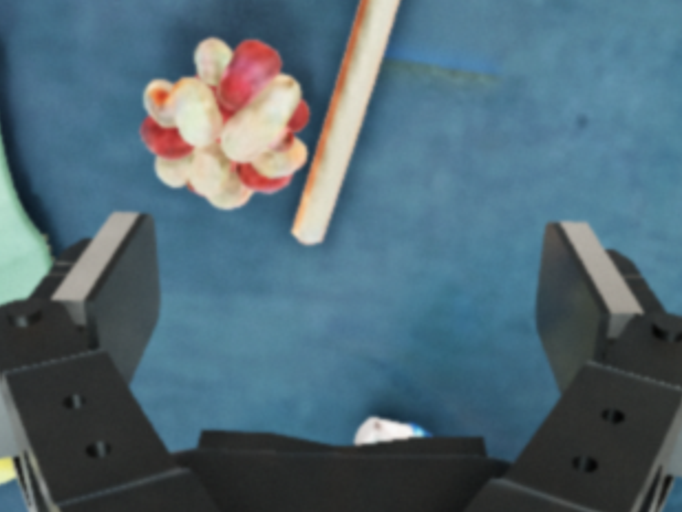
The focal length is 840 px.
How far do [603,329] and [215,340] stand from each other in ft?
1.05

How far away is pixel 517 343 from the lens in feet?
1.36

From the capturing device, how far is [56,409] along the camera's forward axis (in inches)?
3.21

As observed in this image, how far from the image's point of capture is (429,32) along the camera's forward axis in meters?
0.35

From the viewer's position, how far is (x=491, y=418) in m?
0.43

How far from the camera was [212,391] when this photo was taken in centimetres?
43.0

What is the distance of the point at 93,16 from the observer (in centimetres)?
35.4

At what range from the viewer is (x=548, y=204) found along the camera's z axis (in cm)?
38.5

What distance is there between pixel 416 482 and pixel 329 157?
0.29 metres

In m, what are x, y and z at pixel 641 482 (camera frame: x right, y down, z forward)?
(0.028, 0.021, 0.072)

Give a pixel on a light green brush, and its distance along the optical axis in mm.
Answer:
[5, 257], 378 mm

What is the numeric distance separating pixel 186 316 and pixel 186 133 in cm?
13.3

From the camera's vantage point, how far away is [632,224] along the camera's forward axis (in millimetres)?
388

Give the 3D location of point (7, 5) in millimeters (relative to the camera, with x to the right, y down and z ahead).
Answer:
(-151, -113, 351)

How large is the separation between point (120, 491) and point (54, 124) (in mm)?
337
